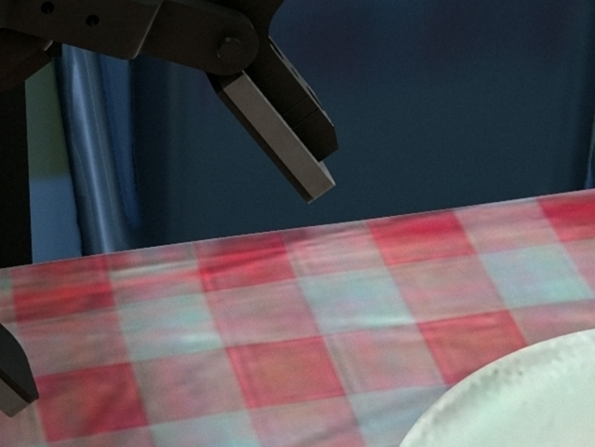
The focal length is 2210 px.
Depth estimate for pixel x=403, y=398, please. Give it in cm. No need to be exact.
About 68 centimetres
Depth estimate for pixel x=95, y=151, please. Give it in cm. No need to be exact.
About 96 centimetres
Depth estimate for pixel x=291, y=101, please. Give it in cm. No need to be exact.
About 44 centimetres
Depth estimate for pixel x=314, y=157, please. Give it in cm. No need to be exact.
About 45 centimetres
Depth estimate for pixel x=229, y=169, please. Give it in cm. No need to be exact.
About 91 centimetres
Depth estimate for pixel x=137, y=44, please. Give it in cm. No need to be exact.
About 41 centimetres
Can you measure pixel x=137, y=44 to pixel x=229, y=169 (cm)? No need to be exact.
About 50 centimetres
